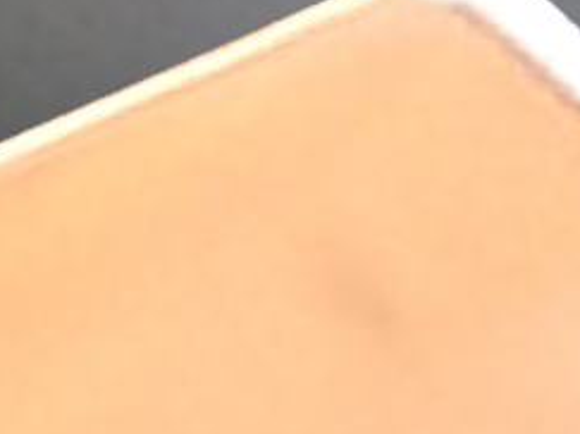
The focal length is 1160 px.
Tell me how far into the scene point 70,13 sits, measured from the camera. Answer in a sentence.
The depth of point 70,13 is 24.8 cm.
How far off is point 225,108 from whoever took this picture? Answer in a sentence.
The image puts point 225,108 at a depth of 13.8 cm.
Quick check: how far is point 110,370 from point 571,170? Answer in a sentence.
The distance of point 110,370 from point 571,170 is about 5.6 cm.
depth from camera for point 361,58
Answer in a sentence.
The depth of point 361,58 is 14.5 cm.
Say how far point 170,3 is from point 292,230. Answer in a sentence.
The vector from point 170,3 to point 292,230 has a length of 13.5 cm.
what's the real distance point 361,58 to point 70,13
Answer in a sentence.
The real-world distance between point 361,58 and point 70,13 is approximately 12.1 cm.
